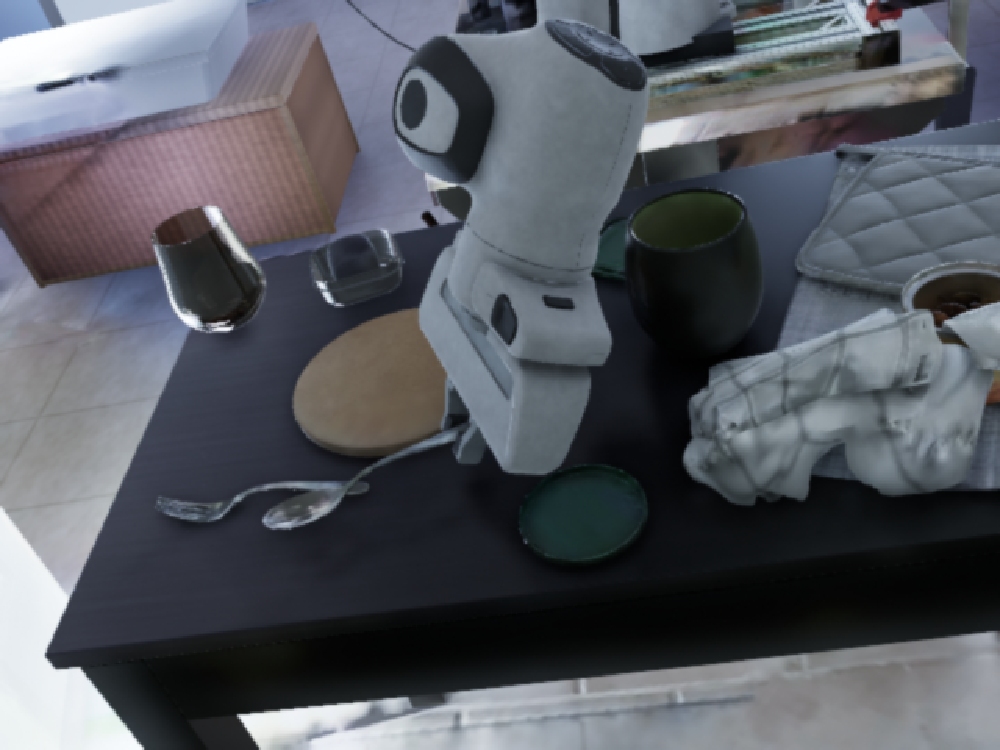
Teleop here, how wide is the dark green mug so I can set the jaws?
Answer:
10.3 cm.
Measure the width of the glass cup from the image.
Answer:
8.4 cm.
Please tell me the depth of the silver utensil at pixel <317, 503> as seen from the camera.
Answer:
73.0 cm.
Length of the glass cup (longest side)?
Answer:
12.2 cm.
